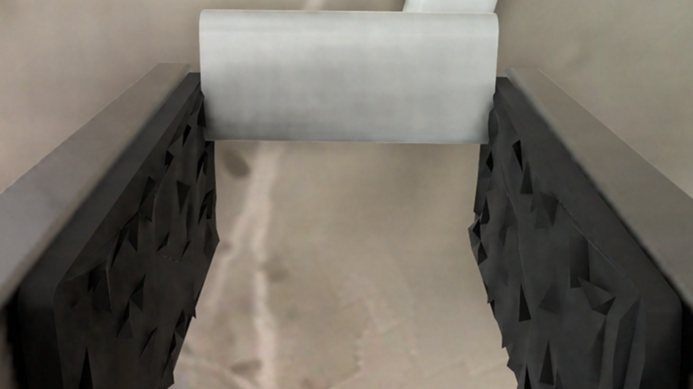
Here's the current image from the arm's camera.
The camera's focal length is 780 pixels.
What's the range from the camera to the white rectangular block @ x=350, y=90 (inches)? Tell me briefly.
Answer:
Depth: 3.3 in.
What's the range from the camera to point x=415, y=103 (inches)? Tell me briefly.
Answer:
Depth: 3.3 in.
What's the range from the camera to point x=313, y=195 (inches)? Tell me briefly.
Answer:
Depth: 5.5 in.
